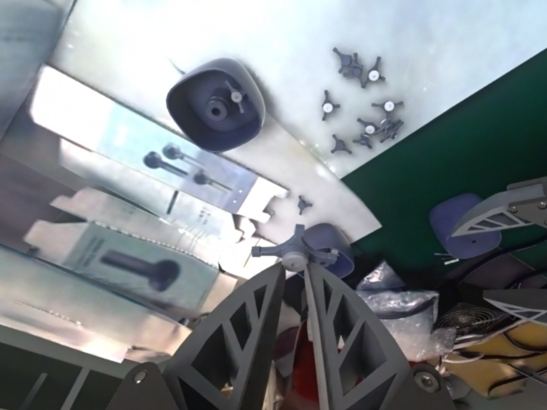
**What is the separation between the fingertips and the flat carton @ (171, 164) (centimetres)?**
29.7 centimetres

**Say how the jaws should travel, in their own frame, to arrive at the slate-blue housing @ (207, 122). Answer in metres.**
0.114 metres left, 0.013 metres up, 0.236 metres forward

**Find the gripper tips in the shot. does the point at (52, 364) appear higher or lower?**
lower

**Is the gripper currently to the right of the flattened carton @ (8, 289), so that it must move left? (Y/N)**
Y

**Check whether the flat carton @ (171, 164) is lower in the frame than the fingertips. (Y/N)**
N

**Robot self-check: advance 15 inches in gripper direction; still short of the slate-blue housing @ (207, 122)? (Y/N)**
N

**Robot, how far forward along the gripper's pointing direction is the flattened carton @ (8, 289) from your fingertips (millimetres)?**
169 millimetres

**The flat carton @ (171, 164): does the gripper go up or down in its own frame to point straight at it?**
down

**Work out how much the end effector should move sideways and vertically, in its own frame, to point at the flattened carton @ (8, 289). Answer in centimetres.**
35.0 centimetres left, 17.4 centimetres down

